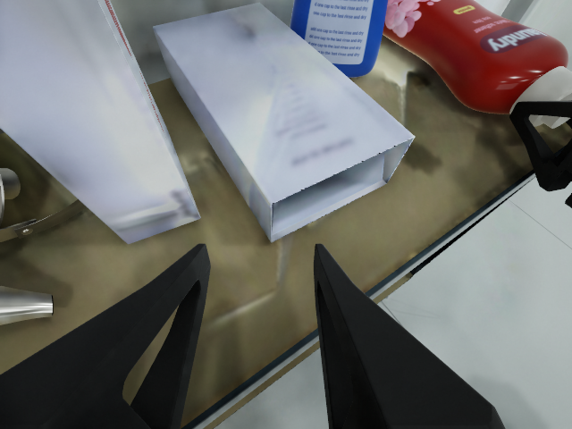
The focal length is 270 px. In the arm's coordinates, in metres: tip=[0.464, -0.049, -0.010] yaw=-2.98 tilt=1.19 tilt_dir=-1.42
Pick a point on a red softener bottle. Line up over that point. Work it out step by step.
Red softener bottle: at (482, 68)
Where the gripper would land: (266, 296)
Gap right in the picture ≈ 0.182 m
Gap up in the picture ≈ 0.187 m
Picture right, in the arm's axes = (cos(yaw), sin(yaw)) = (cos(-2.98), sin(-2.98)) = (-0.987, -0.161)
Picture up, in the arm's axes = (-sin(yaw), cos(yaw)) = (0.161, -0.987)
Move = gap right × picture right + gap up × picture up = 0.182 × (-0.987, -0.161) + 0.187 × (0.161, -0.987) = (-0.150, -0.214) m
Target = tip + move = (0.464, -0.049) + (-0.150, -0.214) = (0.314, -0.263) m
Length of the move = √((-0.150)² + (-0.214)²) = 0.261 m
Lined up before moving (within 0.02 m)? 0.261 ≥ 0.02, so no
